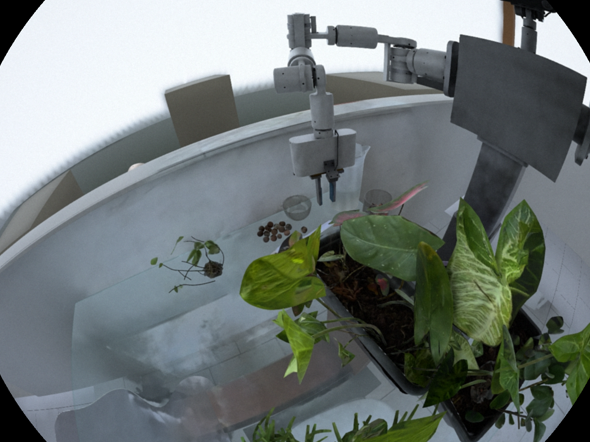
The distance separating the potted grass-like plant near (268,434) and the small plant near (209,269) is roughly 51.1 centimeters.
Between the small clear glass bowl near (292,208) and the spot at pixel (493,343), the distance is 75.6 centimeters.
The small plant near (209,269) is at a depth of 63.7 centimeters.
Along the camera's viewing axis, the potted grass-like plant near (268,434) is 18.9 centimeters out.
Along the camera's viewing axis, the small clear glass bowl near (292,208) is 84.8 centimeters out.
